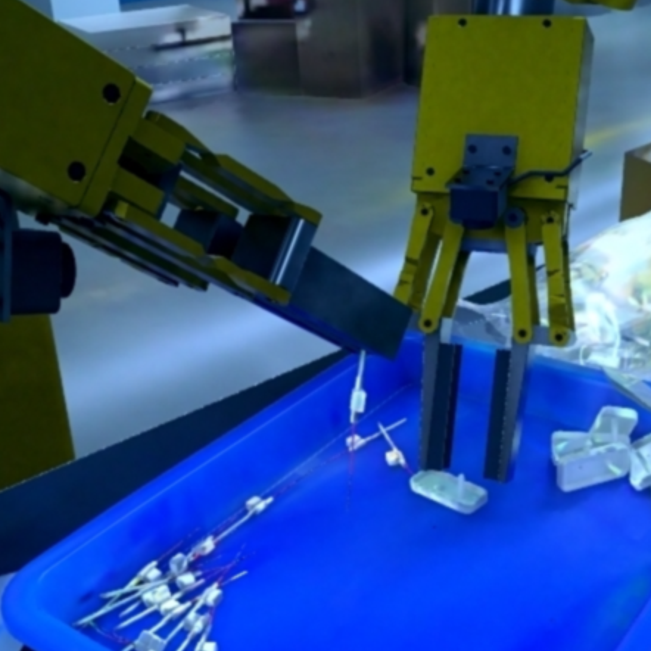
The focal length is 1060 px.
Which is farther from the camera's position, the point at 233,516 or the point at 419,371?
the point at 419,371

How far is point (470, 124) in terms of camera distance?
54.2 centimetres

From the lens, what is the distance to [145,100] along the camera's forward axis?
286mm

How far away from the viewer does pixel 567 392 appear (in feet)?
2.08

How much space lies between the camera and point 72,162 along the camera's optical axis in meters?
0.28

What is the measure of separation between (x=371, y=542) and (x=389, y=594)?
0.04m

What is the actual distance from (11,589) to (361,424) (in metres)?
0.24

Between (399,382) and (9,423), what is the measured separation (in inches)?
14.73

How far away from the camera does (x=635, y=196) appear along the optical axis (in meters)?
2.20

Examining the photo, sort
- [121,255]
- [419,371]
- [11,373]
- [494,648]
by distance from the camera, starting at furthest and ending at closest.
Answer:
[11,373], [419,371], [494,648], [121,255]

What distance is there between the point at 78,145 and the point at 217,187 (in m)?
0.07

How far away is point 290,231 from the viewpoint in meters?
0.33

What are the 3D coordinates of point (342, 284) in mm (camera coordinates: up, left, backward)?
(14, -6, -372)

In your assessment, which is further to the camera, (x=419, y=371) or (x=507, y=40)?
(x=419, y=371)

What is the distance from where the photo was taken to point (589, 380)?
62.5 cm

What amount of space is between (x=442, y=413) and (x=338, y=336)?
17.7 cm

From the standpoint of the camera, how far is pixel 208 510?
56.1 centimetres

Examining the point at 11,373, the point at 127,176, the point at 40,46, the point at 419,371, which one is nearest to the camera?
the point at 40,46

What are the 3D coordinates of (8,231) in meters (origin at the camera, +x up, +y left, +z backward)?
(0.026, 0.088, -0.295)

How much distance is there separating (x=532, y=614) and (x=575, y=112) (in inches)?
9.57

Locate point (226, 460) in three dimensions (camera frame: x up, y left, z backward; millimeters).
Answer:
(-73, 54, -576)

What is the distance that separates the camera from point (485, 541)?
53.4 cm

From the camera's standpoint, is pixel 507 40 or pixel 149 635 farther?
pixel 507 40
